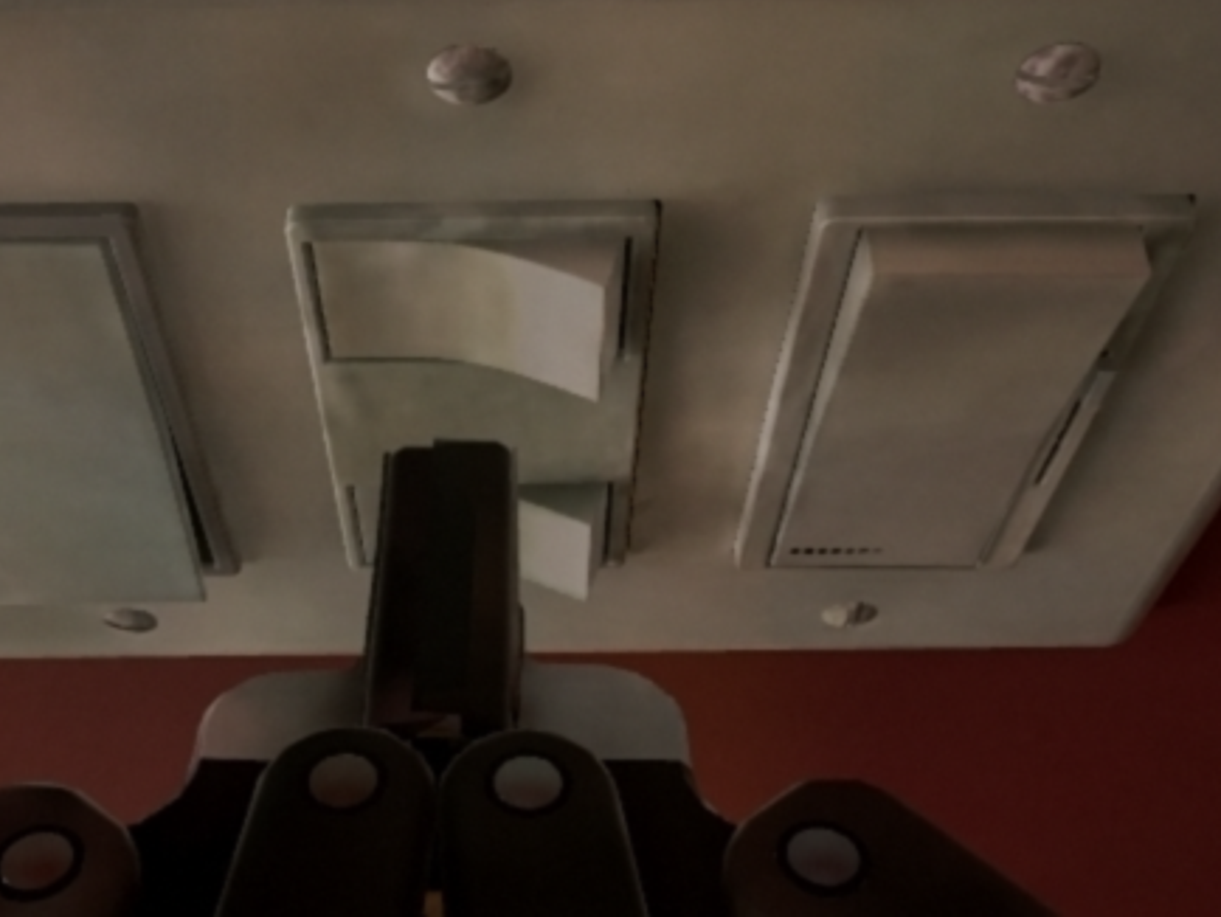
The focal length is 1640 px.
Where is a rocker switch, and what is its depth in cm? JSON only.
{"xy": [1, 381], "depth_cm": 15.9}
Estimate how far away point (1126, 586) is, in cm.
20.2
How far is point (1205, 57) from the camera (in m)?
0.129
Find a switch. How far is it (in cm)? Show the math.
Position in the image: (561, 333)
Endpoints: (323, 319), (618, 319)
Apparent size = 618 - 323 = 295 px
True size ~ 2.8 cm
Distance from the camera = focal length * true size / apparent size = 1640 * 2.8 / 295 = 15.6 cm
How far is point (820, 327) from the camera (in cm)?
15.4
